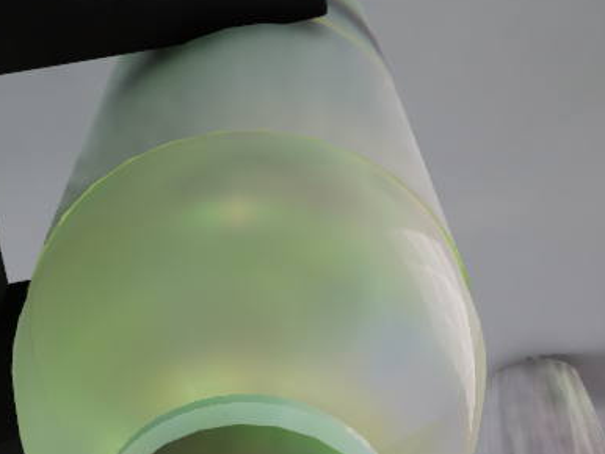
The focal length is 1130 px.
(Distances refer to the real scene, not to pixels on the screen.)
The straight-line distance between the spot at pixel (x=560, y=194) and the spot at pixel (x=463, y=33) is 10.6 cm.
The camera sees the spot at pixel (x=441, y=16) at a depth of 37.8 cm.
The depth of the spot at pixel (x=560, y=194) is 46.3 cm.
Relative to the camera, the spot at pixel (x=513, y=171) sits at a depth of 44.8 cm.
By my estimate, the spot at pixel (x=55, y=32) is 17.9 cm from the camera.
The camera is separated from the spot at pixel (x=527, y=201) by 46.5 cm.
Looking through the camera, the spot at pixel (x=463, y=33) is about 38.5 cm away.
